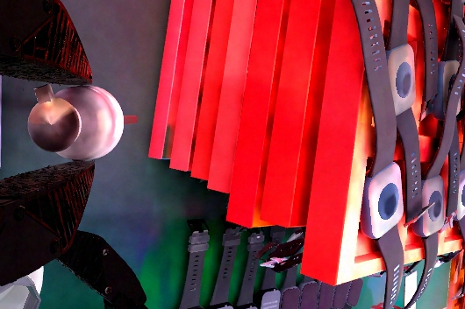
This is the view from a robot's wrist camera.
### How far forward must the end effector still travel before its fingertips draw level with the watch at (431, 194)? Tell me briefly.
Close to 0.138 meters.

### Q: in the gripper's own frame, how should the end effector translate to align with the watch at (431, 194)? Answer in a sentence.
Move 0.204 meters to the right and 0.057 meters down.

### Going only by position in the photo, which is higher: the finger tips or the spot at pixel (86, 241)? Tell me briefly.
The finger tips are higher in the photo.

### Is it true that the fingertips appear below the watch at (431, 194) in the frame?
No.

